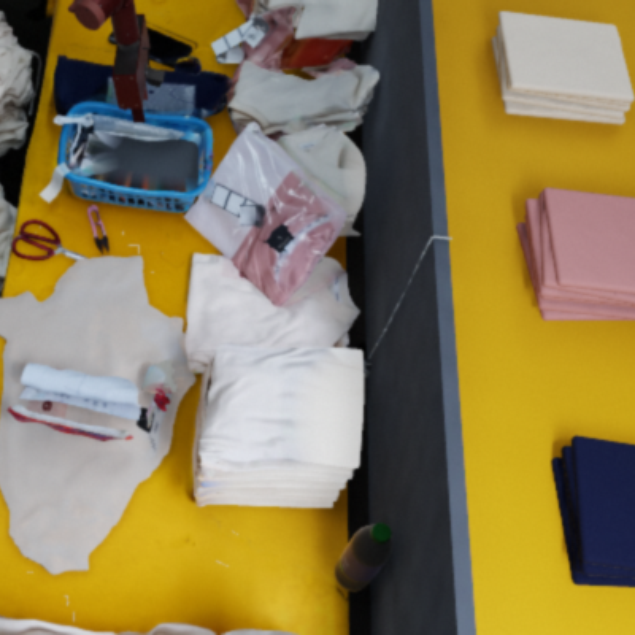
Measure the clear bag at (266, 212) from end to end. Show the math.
Real size ≈ 23.2 cm
Opposite edges: (224, 256), (304, 174)
Size in the image = √((304 - 224)² + (256 - 174)²) = 115 px
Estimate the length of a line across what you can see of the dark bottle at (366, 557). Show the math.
Real size ≈ 6.2 cm
Opposite edges: (347, 545), (380, 567)
Size in the image = √((380 - 347)² + (567 - 545)²) = 40 px
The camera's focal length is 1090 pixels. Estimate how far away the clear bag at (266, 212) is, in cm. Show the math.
Distance from the camera = focal length × real size / size in the image = 1090 × 23.2 / 115 = 219.9 cm
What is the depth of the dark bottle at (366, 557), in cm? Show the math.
Distance from the camera = focal length × real size / size in the image = 1090 × 6.2 / 40 = 168.9 cm
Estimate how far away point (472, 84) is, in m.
2.515
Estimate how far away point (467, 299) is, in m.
2.186
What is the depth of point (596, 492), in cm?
190.6
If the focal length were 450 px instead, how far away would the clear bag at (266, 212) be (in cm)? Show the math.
Distance from the camera = focal length × real size / size in the image = 450 × 23.2 / 115 = 90.8 cm
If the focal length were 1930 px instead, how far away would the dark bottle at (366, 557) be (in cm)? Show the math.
Distance from the camera = focal length × real size / size in the image = 1930 × 6.2 / 40 = 299.1 cm
